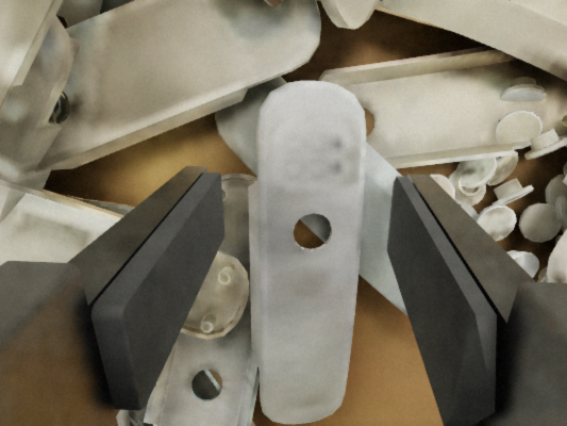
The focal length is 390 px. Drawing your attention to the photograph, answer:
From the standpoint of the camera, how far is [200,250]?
2.51 inches

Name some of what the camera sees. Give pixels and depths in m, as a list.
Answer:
- white elongated plastic casing (309,353): 0.098 m

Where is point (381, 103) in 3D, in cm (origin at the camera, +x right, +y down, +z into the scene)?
(2.8, -3.1, 10.9)

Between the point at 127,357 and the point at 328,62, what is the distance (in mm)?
96

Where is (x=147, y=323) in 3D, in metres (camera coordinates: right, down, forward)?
(-0.015, 0.012, 0.044)

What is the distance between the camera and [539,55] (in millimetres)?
82

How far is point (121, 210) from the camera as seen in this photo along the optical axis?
0.119 metres

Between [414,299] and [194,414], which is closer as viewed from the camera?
[414,299]

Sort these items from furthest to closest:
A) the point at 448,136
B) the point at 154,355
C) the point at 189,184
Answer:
1. the point at 448,136
2. the point at 189,184
3. the point at 154,355

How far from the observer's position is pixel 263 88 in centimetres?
9.9

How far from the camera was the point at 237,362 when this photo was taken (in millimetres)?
115

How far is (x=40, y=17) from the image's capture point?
63 millimetres

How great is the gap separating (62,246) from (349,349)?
3.04 inches

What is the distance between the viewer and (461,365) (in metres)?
0.038

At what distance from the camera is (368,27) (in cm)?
10.8

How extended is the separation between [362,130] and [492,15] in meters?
0.037

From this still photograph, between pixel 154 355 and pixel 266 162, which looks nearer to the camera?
pixel 154 355

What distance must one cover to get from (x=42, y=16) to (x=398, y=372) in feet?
0.406
